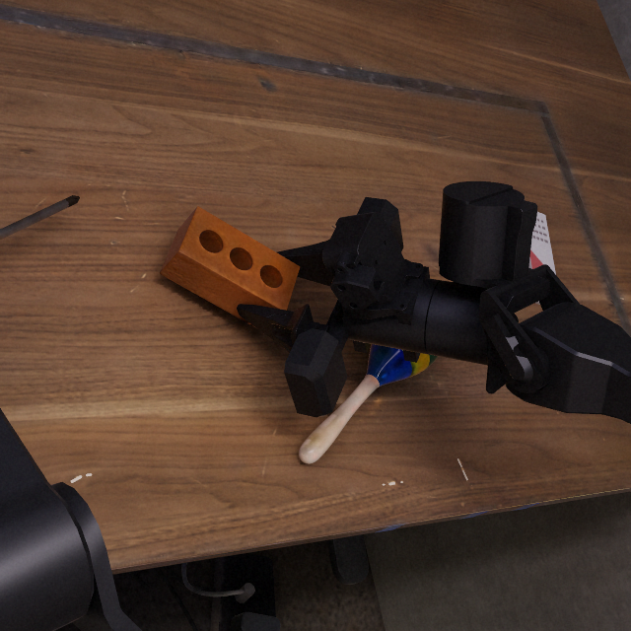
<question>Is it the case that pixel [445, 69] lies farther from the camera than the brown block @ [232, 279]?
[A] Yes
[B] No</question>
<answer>[A]</answer>
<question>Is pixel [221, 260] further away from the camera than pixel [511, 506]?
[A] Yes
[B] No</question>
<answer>[B]</answer>
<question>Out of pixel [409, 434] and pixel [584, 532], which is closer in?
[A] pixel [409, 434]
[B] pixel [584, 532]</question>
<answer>[A]</answer>
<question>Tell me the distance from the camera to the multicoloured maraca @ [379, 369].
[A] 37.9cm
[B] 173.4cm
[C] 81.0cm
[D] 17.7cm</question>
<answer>[C]</answer>
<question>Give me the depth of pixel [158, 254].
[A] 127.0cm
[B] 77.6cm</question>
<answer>[B]</answer>
